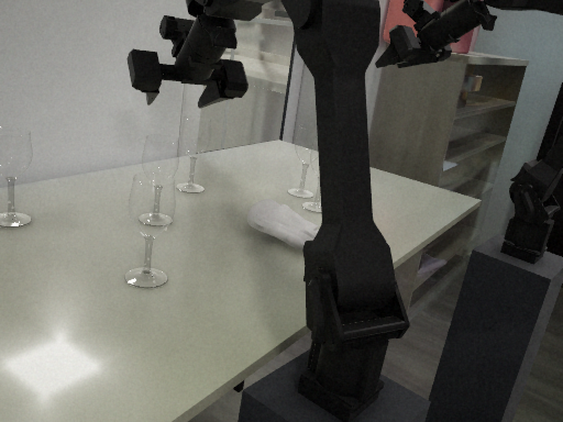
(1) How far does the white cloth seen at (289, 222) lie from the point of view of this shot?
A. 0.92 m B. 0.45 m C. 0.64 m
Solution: A
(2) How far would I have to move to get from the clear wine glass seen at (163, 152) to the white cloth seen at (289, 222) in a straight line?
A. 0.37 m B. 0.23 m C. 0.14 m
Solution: B
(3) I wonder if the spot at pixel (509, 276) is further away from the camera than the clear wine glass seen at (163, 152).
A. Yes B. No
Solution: A
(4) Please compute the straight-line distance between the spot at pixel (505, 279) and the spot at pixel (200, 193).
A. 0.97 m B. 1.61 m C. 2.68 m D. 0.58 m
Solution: D
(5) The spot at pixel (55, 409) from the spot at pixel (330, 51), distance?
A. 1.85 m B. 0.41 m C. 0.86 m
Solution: B
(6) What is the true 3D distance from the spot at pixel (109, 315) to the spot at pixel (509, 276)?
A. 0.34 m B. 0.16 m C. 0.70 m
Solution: C
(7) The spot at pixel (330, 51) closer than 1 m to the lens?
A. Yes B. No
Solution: A
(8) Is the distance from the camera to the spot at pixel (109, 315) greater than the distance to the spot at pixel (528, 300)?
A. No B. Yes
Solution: A
